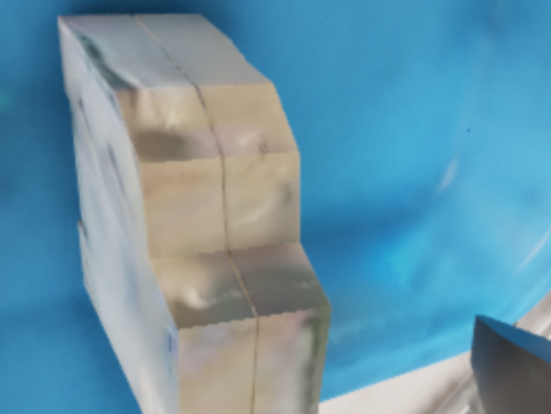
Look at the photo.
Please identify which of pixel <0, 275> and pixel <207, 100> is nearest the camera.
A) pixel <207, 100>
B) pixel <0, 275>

A

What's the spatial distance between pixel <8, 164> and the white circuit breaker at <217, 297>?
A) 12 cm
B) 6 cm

B

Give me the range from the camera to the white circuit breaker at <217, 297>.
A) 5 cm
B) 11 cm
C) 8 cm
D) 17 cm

D

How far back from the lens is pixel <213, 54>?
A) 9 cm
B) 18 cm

B

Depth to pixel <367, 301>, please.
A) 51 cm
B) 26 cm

B

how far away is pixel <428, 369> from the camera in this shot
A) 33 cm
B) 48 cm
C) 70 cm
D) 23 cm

A

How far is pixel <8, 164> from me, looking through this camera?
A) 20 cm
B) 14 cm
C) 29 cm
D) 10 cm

A

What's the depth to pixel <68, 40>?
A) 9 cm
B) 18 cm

B

